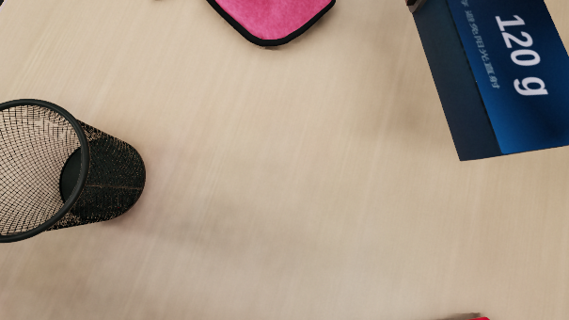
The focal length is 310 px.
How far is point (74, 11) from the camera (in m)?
0.335
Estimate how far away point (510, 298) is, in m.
0.272
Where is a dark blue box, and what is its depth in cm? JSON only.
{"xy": [479, 40], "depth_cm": 18.4}
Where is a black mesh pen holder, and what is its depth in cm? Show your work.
Position in the image: (82, 173)
Opposite edges: (23, 98), (53, 229)
Apparent span = sqrt((53 - 23)^2 + (229 - 98)^2) = 134 px
Physical span ≈ 9.0 cm
Depth = focal length * physical span / apparent span = 310 * 9.0 / 134 = 20.8 cm
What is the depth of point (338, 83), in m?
0.318
